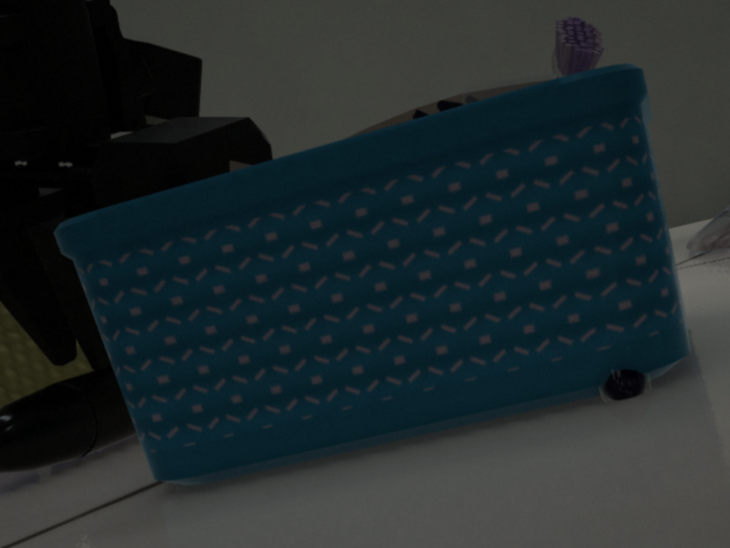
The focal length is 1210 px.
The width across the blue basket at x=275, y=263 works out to 6.7 centimeters.
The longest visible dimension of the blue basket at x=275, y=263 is 13.1 centimeters.
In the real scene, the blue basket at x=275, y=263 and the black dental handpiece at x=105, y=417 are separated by 17.3 centimeters, point to point.
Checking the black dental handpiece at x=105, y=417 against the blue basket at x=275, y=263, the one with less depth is the blue basket.
